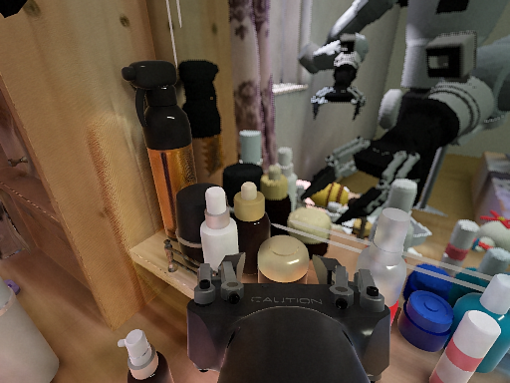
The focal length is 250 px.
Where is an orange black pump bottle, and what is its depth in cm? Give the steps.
Location: (169, 154)
Edges: (148, 153), (191, 141)
Size in pixels = √((191 − 148)² + (153 − 141)²) = 45 px
True size ≈ 4.7 cm
Distance = focal length × true size / size in pixels = 250 × 4.7 / 45 = 26.1 cm
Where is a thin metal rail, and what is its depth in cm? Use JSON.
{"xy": [167, 248], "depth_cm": 26.4}
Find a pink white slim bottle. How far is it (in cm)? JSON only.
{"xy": [456, 367], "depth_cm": 15.5}
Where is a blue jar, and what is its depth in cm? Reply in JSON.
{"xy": [435, 339], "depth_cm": 18.9}
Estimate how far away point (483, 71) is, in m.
0.143
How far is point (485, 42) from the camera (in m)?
0.138
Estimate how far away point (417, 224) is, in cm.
19.6
